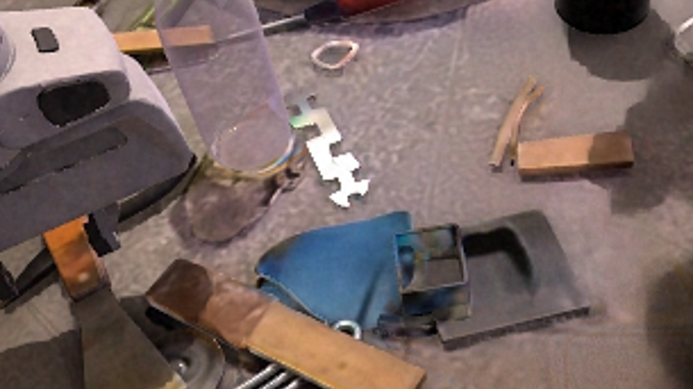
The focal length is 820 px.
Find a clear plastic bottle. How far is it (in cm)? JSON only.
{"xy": [246, 128], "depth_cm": 56.2}
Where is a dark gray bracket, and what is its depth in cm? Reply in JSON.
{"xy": [514, 269], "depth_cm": 52.8}
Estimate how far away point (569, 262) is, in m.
0.530
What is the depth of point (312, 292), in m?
0.522
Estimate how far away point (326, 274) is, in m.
0.527
